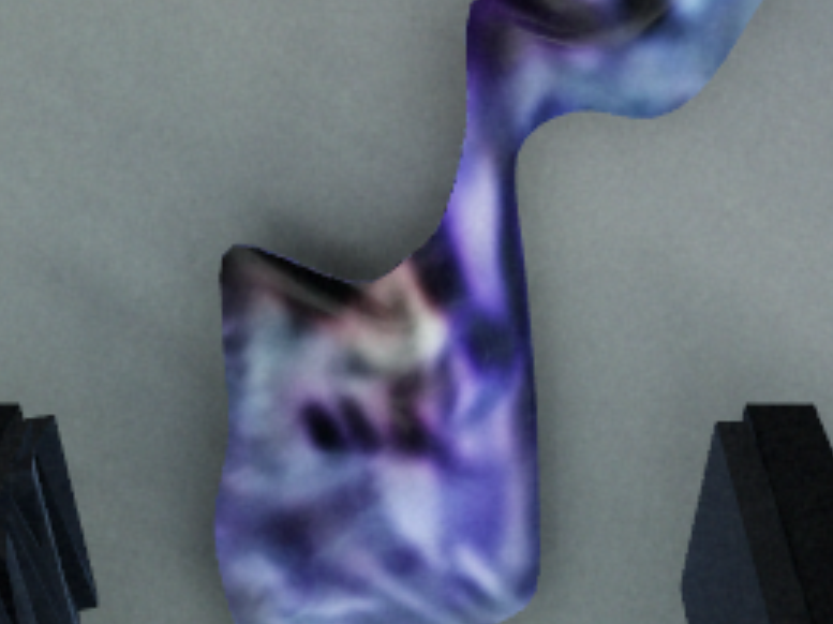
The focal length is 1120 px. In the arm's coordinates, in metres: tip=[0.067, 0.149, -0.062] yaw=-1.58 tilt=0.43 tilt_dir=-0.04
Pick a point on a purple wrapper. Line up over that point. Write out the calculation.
Purple wrapper: at (355, 500)
Where the gripper would land: (389, 433)
Offset right in the image ≈ -0.005 m
Offset up in the image ≈ -0.009 m
Image right, in the arm's axes = (cos(yaw), sin(yaw)) = (cos(-1.58), sin(-1.58)) = (-0.009, -1.000)
Image up, in the arm's axes = (-sin(yaw), cos(yaw)) = (1.000, -0.009)
Move = offset right × image right + offset up × image up = -0.005 × (-0.009, -1.000) + (-0.009) × (1.000, -0.009) = (-0.009, 0.005) m
New position = tip + move = (0.067, 0.149) + (-0.009, 0.005) = (0.058, 0.154) m
Distance to move = √((-0.009)² + 0.005²) = 0.010 m
Lined up already (within 0.02 m)? 0.010 < 0.02, so yes
